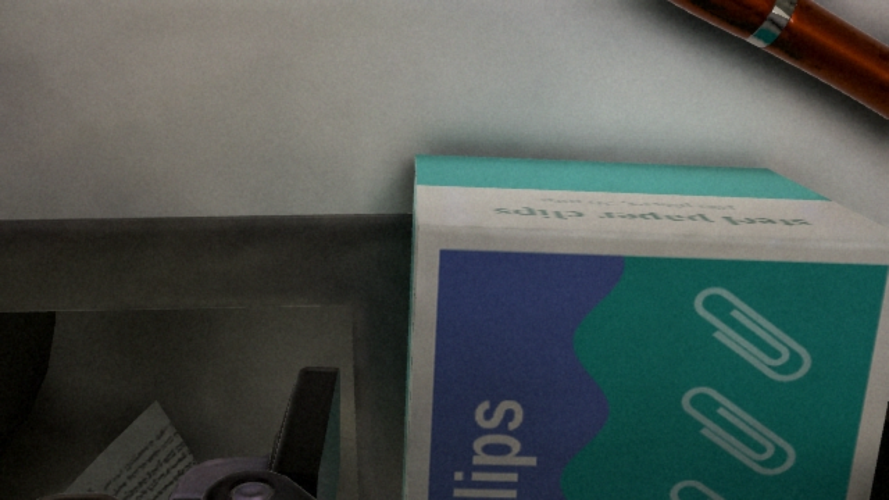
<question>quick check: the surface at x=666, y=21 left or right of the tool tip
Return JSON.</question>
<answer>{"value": "right"}</answer>
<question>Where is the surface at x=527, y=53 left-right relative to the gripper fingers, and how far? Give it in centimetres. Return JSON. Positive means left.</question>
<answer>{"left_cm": 0.8}</answer>
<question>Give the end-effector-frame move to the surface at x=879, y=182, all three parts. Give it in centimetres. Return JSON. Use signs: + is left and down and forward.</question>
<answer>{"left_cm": -6.4, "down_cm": -3.4, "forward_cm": 2.6}</answer>
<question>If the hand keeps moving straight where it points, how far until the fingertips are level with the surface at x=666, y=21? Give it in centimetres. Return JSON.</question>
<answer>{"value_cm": 2.7}</answer>
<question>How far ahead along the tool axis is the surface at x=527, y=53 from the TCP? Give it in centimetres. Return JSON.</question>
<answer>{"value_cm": 2.7}</answer>
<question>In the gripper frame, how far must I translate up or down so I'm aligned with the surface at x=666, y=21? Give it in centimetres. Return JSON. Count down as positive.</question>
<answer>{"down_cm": -6.6}</answer>
